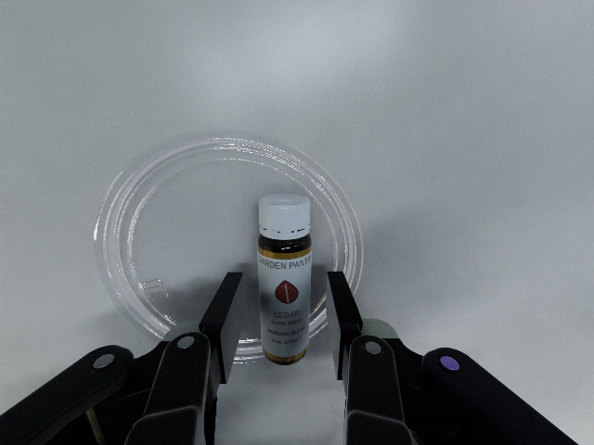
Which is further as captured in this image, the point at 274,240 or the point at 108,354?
the point at 274,240

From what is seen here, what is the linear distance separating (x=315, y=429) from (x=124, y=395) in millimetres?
162

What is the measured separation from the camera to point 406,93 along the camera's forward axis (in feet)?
0.346

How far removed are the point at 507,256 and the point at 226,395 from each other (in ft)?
0.603

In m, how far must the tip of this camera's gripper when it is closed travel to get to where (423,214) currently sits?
0.077

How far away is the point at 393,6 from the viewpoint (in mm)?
95

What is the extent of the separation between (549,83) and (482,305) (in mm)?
115

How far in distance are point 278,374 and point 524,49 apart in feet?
0.661

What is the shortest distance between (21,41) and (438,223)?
187 mm

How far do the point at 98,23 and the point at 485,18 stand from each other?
0.146 m

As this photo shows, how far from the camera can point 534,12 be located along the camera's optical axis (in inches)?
3.88

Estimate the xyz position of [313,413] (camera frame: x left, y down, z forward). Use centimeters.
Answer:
(-1.1, 12.8, 16.9)

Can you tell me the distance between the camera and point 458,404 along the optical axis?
2.24 inches

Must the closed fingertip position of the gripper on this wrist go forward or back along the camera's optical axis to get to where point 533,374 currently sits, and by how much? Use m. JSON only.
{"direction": "forward", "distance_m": 0.054}

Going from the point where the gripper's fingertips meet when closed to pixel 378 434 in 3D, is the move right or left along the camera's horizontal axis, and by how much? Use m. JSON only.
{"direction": "right", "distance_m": 0.020}

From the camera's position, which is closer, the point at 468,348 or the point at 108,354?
the point at 108,354

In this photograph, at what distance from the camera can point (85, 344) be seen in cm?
13.8

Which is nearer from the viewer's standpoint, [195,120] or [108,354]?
[108,354]

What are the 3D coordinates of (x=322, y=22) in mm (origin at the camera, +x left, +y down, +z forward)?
(-10, -76, 95)

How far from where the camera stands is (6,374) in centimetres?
14.1

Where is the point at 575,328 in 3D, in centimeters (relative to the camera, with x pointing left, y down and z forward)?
(-17.6, 6.7, 15.9)

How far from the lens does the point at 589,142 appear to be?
0.387ft

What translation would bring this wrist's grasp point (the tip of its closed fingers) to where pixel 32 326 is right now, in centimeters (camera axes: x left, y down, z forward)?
(13.4, 2.3, 1.5)

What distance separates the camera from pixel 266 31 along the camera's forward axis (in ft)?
0.311

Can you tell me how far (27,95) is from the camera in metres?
0.097

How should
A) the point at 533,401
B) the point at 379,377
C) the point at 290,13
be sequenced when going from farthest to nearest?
1. the point at 533,401
2. the point at 290,13
3. the point at 379,377

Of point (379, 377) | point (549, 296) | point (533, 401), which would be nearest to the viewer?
point (379, 377)
